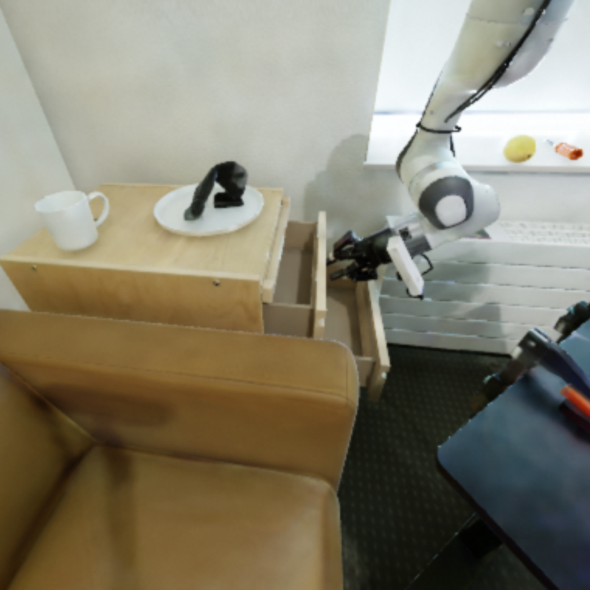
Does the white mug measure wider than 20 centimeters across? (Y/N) N
